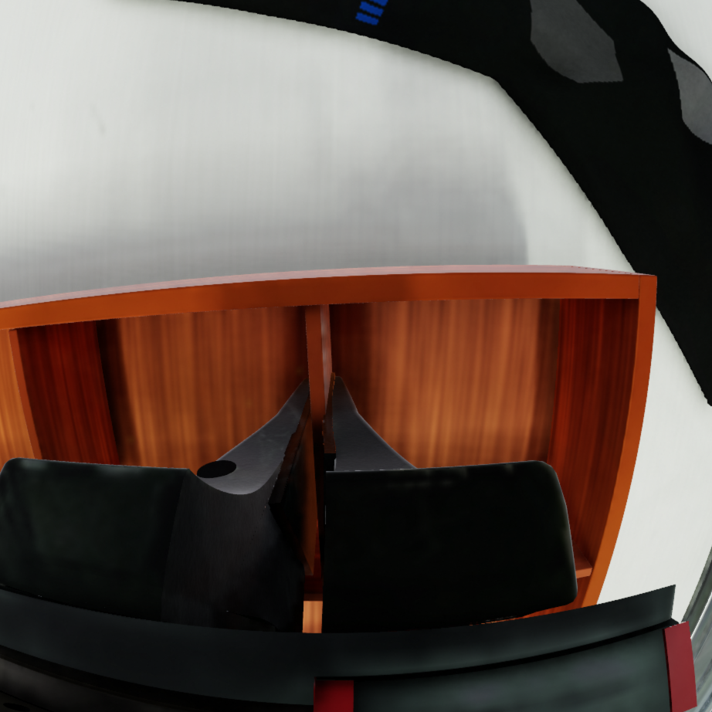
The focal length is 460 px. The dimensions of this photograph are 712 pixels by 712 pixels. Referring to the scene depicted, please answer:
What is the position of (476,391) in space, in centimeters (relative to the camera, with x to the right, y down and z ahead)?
(4.2, 1.2, 15.8)

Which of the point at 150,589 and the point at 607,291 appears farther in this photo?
the point at 607,291

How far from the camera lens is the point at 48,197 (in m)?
0.175

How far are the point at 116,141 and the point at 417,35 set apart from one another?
13.8 centimetres

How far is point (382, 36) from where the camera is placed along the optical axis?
6.32 inches

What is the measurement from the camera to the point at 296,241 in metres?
0.179

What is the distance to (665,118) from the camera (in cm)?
15.4

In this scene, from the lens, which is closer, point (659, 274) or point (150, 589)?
point (150, 589)

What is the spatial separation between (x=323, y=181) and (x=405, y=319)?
0.224 feet

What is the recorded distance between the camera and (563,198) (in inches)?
6.89

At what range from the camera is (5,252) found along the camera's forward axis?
0.588 ft

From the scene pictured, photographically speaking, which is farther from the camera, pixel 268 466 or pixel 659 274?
pixel 659 274

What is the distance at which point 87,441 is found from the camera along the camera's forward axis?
0.138 meters

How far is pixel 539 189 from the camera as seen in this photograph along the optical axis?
175 millimetres

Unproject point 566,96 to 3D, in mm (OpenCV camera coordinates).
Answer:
(86, -104, 154)

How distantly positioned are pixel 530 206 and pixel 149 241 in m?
0.160

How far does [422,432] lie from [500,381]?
0.109 feet

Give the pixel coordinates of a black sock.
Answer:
[645, 167]
